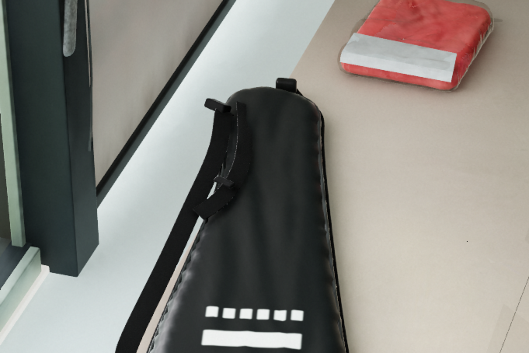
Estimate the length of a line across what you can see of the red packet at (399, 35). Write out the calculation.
Physical size: about 16.8 cm
Opposite edges: (352, 28), (480, 49)
Apparent size = sqrt((480 - 352)^2 + (49 - 28)^2) = 130 px
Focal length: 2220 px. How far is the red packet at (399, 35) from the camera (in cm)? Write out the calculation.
Depth = focal length * physical size / apparent size = 2220 * 16.8 / 130 = 286.9 cm
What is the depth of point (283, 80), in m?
2.781
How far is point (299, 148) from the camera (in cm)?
266.6
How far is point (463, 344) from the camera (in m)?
2.430
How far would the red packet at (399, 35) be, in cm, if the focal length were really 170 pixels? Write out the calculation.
Depth = focal length * physical size / apparent size = 170 * 16.8 / 130 = 22.0 cm
